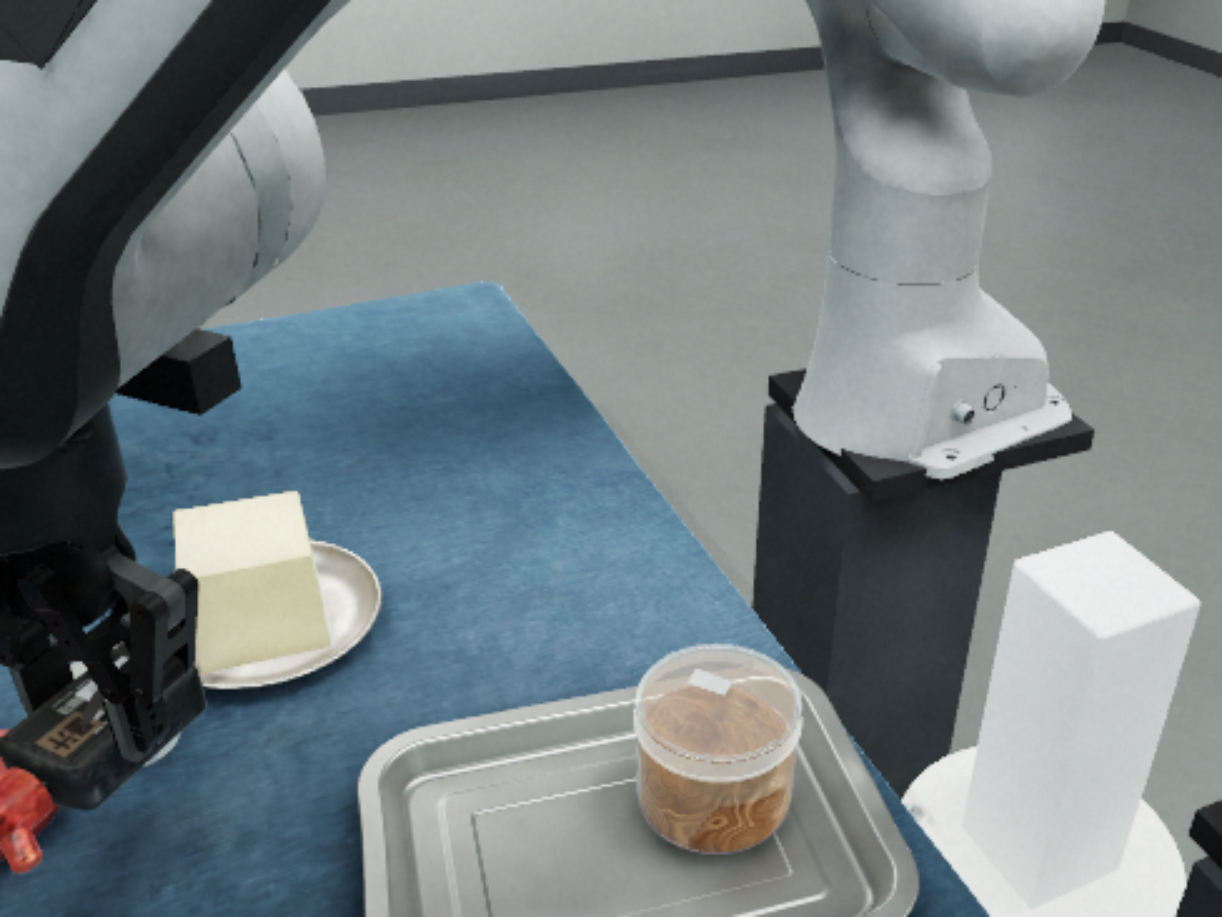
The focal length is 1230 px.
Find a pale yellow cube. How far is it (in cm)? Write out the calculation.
Location: (266, 597)
Opposite edges: (232, 501), (265, 660)
Apparent span = √((265 − 232)² + (660 − 501)²) = 162 px
True span ≈ 9.7 cm
Depth = focal length × true span / apparent span = 1230 × 9.7 / 162 = 73.6 cm
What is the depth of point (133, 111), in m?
0.269
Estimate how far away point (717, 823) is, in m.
0.599
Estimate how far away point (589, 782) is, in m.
0.650
